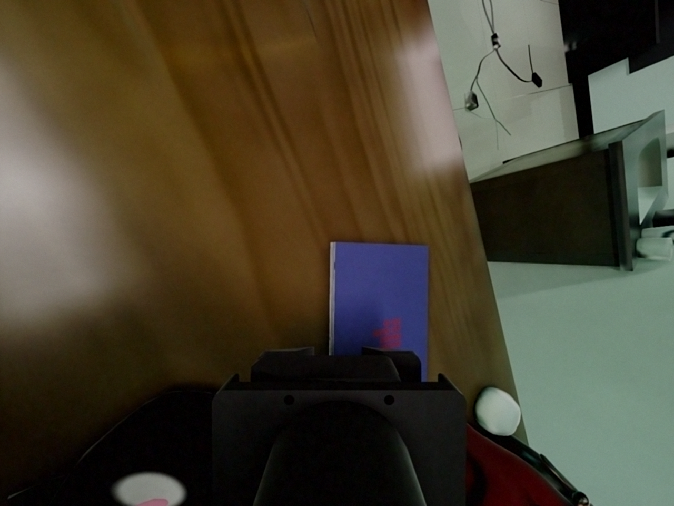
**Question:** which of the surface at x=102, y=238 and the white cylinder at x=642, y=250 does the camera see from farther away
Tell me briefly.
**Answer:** The more distant is the white cylinder at x=642, y=250.

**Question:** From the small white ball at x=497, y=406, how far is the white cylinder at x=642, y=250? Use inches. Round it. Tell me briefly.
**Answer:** Around 43in, point to point.

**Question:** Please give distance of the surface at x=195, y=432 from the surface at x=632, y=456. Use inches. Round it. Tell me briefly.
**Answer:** Roughly 30in in a straight line.

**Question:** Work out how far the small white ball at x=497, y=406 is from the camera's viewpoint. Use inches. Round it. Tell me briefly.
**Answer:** 14in or so.

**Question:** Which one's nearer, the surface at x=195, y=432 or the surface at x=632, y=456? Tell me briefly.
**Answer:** The surface at x=195, y=432 sits closer.

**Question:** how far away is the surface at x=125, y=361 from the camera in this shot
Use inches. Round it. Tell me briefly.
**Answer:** Roughly 6in from the viewpoint.

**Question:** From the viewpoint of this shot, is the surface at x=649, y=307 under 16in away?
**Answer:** No

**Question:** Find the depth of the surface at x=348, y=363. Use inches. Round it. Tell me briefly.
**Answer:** Roughly 5in.

